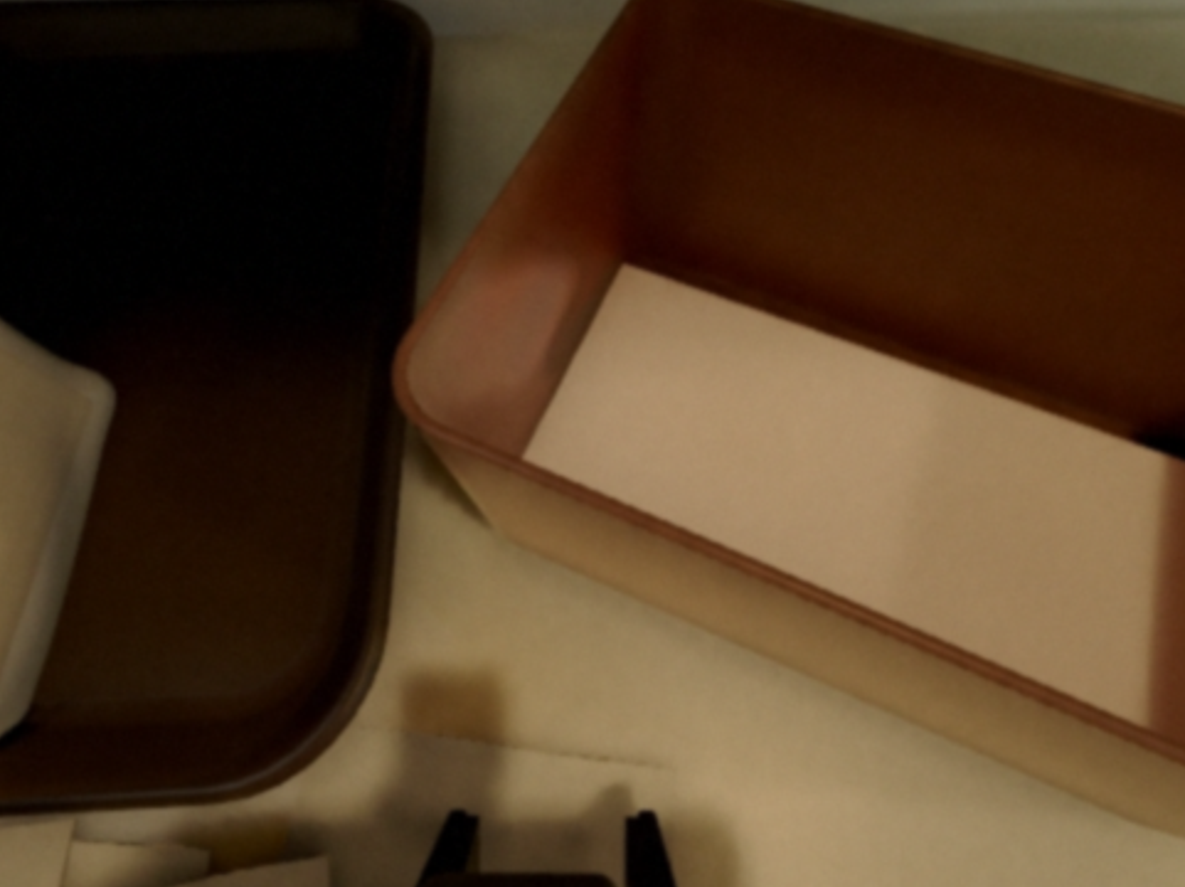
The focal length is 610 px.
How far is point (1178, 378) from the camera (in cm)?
17.8
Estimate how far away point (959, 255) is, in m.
0.174
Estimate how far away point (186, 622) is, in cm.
17.6
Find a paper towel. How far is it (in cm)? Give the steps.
Pixel: (109, 863)
Opposite edges: (64, 878), (201, 878)
Size in pixels = 201 - 64 = 137 px
True size: about 3.5 cm
Depth = focal length * true size / size in pixels = 610 * 3.5 / 137 = 15.6 cm
